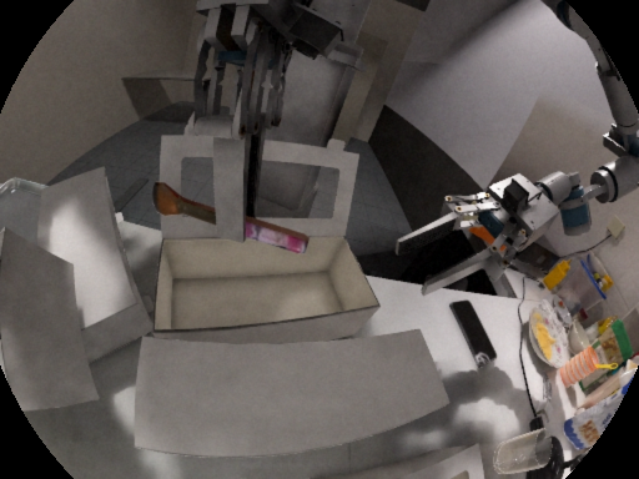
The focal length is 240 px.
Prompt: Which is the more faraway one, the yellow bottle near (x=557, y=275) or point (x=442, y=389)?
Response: The yellow bottle near (x=557, y=275)

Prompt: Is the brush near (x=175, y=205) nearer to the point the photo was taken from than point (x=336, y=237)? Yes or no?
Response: Yes

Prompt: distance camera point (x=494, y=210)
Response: 21.9 centimeters

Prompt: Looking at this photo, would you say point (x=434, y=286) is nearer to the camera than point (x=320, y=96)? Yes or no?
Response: Yes

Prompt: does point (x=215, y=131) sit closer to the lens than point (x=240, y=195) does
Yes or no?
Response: Yes

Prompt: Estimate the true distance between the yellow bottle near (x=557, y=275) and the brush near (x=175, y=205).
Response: 124.6 centimeters

